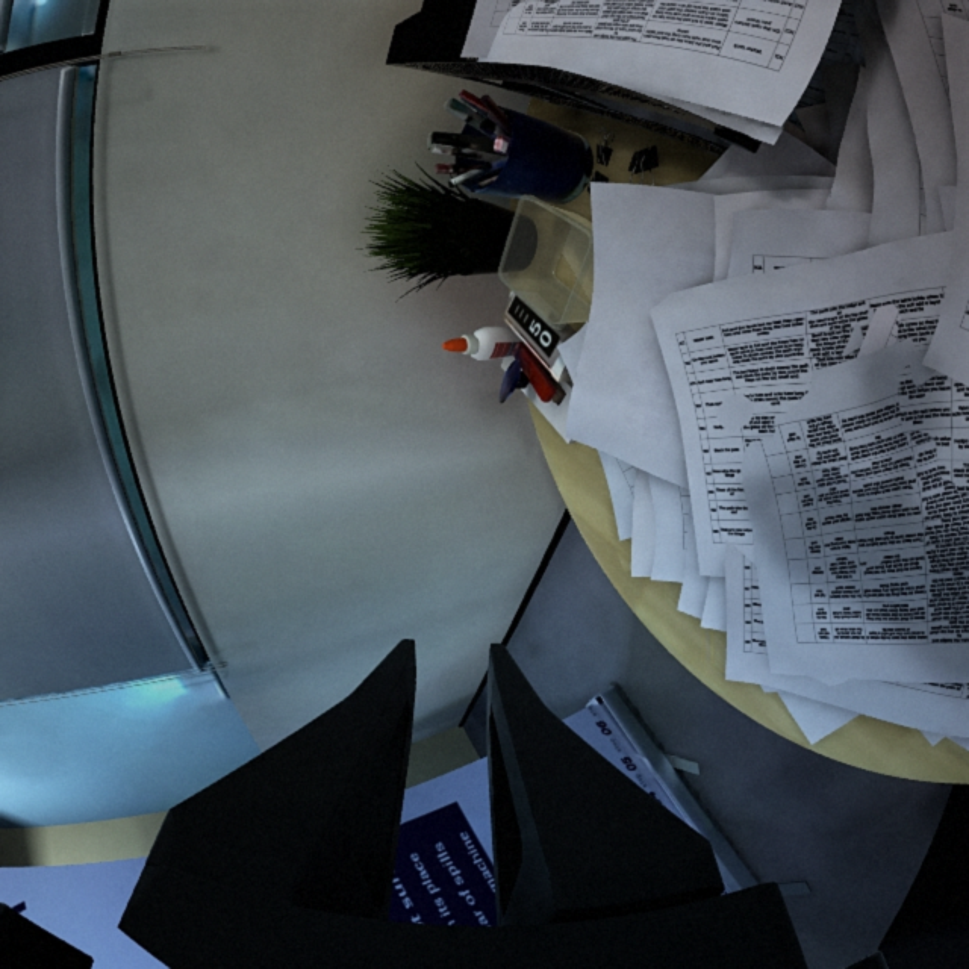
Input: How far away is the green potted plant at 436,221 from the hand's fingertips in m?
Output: approx 0.421 m
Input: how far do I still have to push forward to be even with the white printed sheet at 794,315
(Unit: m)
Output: 0.158 m.
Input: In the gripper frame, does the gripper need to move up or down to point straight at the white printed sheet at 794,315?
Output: The gripper should go up.
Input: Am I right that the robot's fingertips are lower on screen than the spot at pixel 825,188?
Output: Yes.
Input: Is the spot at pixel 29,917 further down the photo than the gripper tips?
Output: Yes.
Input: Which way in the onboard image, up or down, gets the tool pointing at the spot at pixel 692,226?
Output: Go up.
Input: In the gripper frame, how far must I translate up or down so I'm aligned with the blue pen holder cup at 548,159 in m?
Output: About 0.215 m up.
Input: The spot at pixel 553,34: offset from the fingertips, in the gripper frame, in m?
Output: Measured from the fingertips in the end effector's frame, the spot at pixel 553,34 lies 0.055 m right, 0.273 m up and 0.219 m forward.
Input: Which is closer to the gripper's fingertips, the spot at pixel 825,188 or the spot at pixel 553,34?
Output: The nearer one: the spot at pixel 825,188.
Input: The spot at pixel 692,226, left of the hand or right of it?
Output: Confirmed: right.
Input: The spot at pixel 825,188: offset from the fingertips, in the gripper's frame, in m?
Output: Move 0.195 m right, 0.164 m up and 0.136 m forward.
